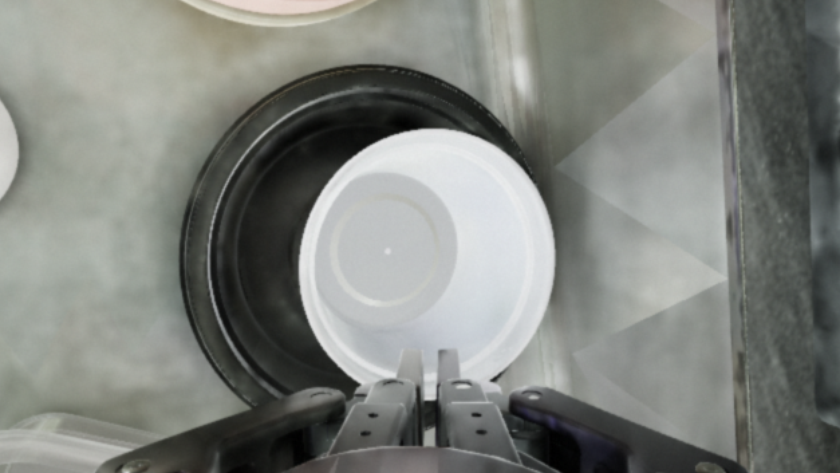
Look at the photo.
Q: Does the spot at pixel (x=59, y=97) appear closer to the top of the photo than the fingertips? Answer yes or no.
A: yes
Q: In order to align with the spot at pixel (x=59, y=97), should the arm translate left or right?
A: left
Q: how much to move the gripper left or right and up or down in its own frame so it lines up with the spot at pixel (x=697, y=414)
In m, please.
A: 0.118 meters to the right; 0.037 meters down
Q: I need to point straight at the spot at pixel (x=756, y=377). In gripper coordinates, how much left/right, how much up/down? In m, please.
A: 0.131 meters to the right; 0.011 meters down
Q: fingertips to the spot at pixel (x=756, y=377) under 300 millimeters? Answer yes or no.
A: yes
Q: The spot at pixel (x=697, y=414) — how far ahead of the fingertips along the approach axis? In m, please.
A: 0.057 meters
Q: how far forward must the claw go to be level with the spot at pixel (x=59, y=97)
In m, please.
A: 0.072 meters
